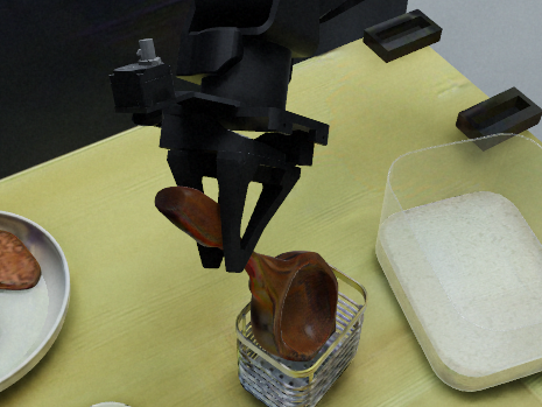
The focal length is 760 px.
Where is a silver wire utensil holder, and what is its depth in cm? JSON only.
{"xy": [286, 378], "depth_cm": 65.8}
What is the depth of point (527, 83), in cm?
209.3
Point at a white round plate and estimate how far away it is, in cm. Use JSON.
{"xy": [30, 316], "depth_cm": 69.0}
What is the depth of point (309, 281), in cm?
60.2
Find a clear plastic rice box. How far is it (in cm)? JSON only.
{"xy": [474, 366], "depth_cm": 62.4}
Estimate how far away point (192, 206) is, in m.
0.457
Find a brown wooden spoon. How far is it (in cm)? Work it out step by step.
Pixel: (289, 317)
Edges: (291, 251), (291, 360)
Span in pixels = 360 - 251 = 109 px
Real span ≈ 8.2 cm
Depth = focal length × real span / span in pixels = 760 × 8.2 / 109 = 57.2 cm
